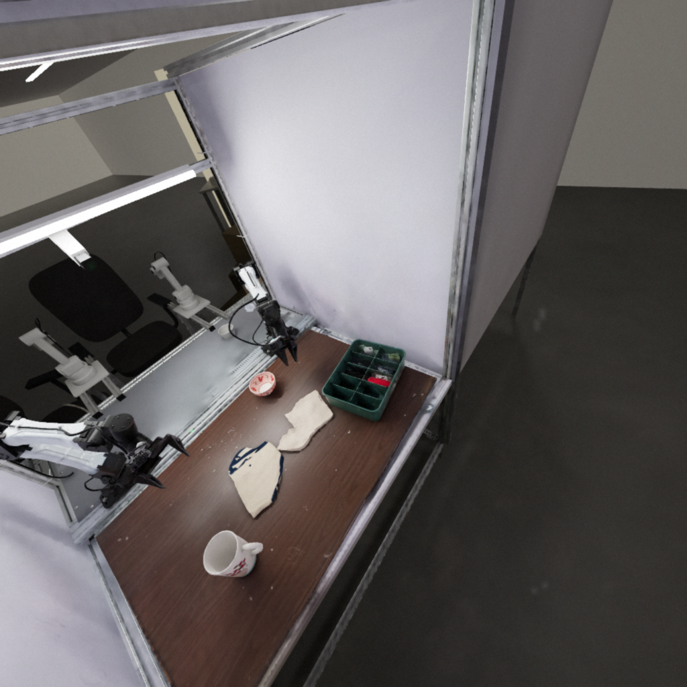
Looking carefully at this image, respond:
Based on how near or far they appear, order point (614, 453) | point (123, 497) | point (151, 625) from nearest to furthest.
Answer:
1. point (151, 625)
2. point (123, 497)
3. point (614, 453)

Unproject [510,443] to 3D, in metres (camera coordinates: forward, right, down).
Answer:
(1.619, 0.945, 0.565)

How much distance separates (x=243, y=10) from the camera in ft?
0.631

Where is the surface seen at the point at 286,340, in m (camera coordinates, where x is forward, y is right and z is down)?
(1.114, -0.224, -0.012)

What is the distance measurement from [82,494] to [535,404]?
225.9 cm

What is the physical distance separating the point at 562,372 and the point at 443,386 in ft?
4.217

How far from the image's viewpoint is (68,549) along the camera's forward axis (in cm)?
90.2

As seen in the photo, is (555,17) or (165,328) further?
(165,328)

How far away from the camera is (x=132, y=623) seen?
79.9 centimetres

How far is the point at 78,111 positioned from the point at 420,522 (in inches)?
80.83

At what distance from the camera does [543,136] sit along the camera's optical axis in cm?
96.2

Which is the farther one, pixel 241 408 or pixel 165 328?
pixel 165 328

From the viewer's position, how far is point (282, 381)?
125.9 centimetres

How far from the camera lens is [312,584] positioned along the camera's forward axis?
2.455ft

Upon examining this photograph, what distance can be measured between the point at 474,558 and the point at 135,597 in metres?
1.314

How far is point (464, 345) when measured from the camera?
1.079 metres

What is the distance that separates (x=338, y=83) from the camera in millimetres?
695
